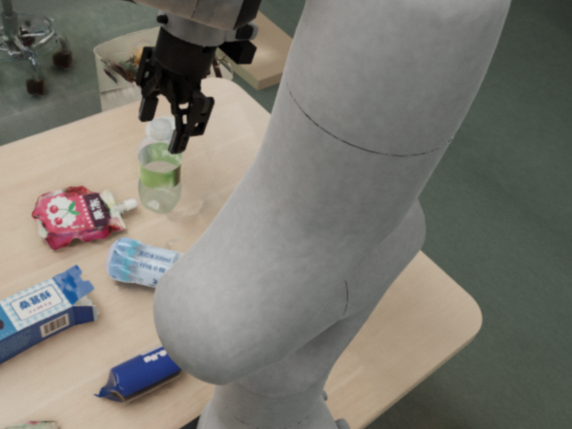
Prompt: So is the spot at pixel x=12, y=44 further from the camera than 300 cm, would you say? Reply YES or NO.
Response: NO

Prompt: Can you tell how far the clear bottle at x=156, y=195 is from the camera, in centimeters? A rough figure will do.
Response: approx. 97 cm

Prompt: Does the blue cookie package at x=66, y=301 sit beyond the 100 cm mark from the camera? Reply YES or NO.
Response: NO

